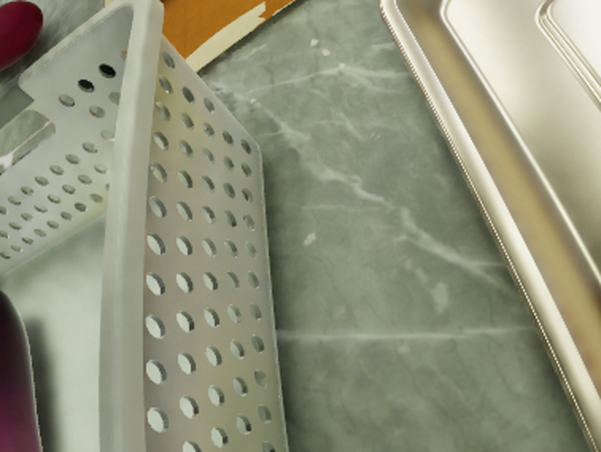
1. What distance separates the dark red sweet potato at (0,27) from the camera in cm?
41.4 centimeters
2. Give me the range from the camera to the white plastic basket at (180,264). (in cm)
16.4 centimeters
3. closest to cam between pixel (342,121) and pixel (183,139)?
Pixel (183,139)
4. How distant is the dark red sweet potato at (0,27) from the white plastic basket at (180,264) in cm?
35.4 centimeters
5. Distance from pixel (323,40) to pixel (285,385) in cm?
14.4 centimeters
